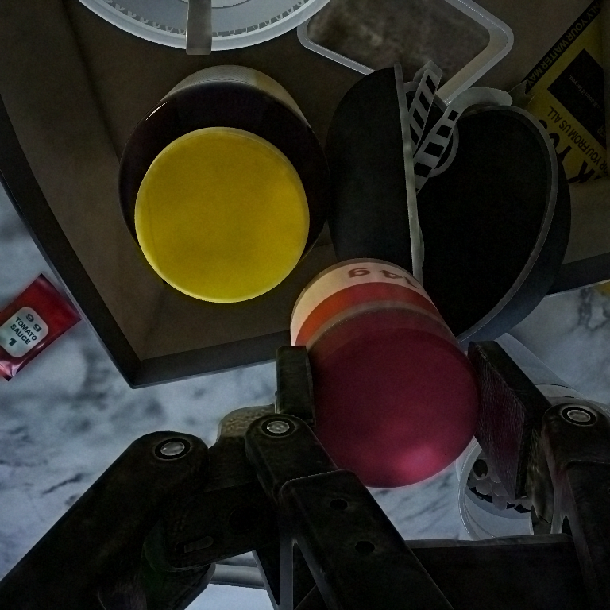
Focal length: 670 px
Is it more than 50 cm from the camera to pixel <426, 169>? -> no
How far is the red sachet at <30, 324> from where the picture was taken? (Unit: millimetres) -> 385
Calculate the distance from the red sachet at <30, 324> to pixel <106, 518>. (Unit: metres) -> 0.316
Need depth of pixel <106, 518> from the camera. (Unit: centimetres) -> 9.7
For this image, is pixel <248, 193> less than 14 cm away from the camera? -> no
